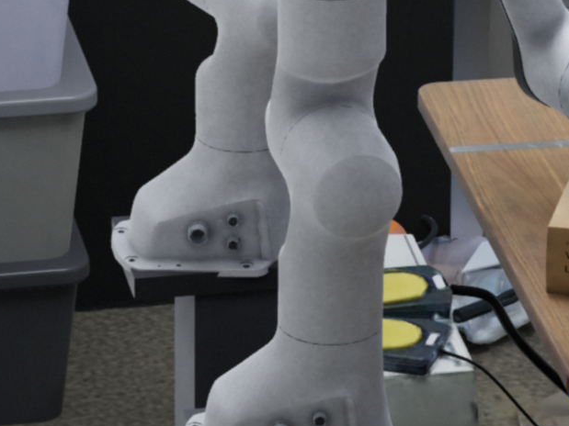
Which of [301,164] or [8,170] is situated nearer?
[301,164]

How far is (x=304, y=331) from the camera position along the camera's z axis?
4.255 m

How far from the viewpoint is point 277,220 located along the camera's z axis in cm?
473.9

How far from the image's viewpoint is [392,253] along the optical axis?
20.153ft

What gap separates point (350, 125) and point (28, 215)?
202.8 centimetres

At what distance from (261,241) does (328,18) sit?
2.215ft

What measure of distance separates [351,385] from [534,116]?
1009mm

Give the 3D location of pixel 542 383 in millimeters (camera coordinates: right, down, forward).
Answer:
(405, 268, 6417)

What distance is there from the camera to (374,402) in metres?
4.303

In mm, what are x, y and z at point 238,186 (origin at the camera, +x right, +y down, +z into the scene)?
(-53, -30, 4713)

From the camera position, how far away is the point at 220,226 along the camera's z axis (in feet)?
15.497

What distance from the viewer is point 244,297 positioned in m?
4.759

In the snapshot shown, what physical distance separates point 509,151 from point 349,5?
1034mm

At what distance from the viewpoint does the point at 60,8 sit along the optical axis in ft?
19.697

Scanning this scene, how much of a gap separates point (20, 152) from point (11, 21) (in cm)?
20.8

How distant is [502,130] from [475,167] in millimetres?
120

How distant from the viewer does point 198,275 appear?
185.74 inches

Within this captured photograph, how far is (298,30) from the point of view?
411.8cm

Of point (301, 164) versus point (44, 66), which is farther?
point (44, 66)

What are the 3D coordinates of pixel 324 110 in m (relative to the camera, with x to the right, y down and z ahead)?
(0.041, -0.105, 4.190)
